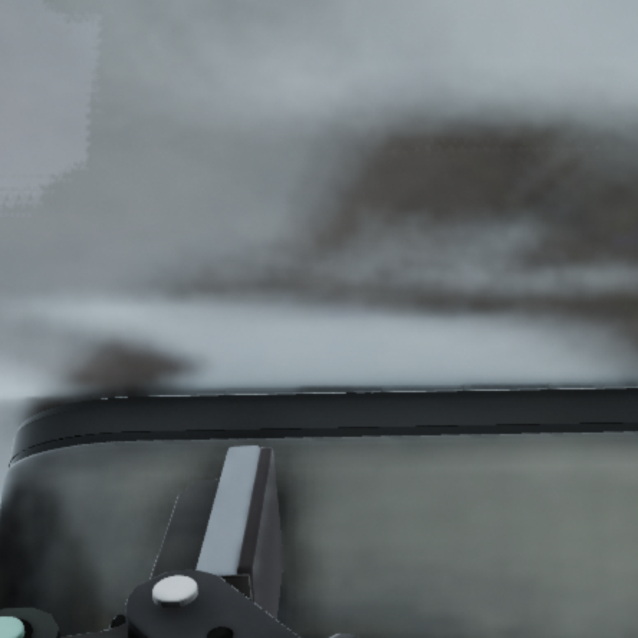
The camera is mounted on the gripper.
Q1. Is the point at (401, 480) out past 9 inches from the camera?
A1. no

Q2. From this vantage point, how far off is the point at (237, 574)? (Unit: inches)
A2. The distance between the lens and the point at (237, 574) is 4.6 inches.

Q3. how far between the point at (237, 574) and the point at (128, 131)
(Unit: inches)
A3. The real-world distance between the point at (237, 574) and the point at (128, 131) is approximately 2.1 inches.

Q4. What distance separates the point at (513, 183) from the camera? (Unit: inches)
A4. The range from the camera to the point at (513, 183) is 4.4 inches.

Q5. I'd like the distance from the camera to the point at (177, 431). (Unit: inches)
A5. The z-distance from the camera to the point at (177, 431) is 6.6 inches.

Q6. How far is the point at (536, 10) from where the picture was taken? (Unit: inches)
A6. Along the camera's viewing axis, the point at (536, 10) is 3.4 inches out.

